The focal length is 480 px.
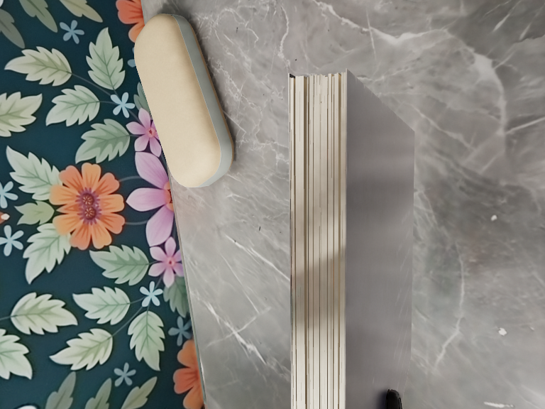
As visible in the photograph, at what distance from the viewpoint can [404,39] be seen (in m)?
0.331

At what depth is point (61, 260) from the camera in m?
0.558

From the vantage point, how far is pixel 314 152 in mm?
104

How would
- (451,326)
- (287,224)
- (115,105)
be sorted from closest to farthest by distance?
(451,326) < (287,224) < (115,105)

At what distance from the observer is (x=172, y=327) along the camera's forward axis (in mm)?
646

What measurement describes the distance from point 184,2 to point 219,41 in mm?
75

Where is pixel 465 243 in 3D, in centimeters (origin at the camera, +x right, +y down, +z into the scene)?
(12.9, 2.6, 31.8)

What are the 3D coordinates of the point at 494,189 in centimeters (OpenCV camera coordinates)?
(14.0, -1.0, 30.0)

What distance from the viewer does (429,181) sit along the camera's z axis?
13.03 inches

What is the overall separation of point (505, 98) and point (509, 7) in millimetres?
52

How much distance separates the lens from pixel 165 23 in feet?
1.540

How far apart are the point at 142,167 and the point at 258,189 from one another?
9.45 inches

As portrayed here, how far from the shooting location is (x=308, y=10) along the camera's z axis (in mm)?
387

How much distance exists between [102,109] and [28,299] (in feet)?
0.802

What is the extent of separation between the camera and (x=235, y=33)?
45.3cm

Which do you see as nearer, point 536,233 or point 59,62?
point 536,233

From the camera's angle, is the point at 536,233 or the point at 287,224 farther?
the point at 287,224
